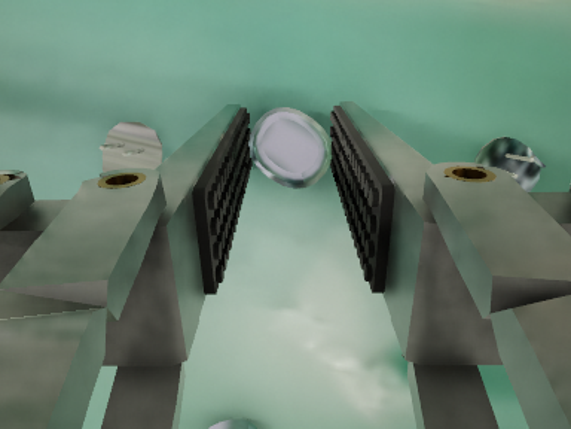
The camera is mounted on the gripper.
distance from the short grey cylinder at (301,139) to the point at (445,343) is roughly 9cm
Relative to the point at (198,262), the short grey cylinder at (301,139) is further back by 7cm.
The picture puts the point at (449,303) at a depth of 5cm.
From where the picture was taken, the point at (385,237) is about 7cm away.
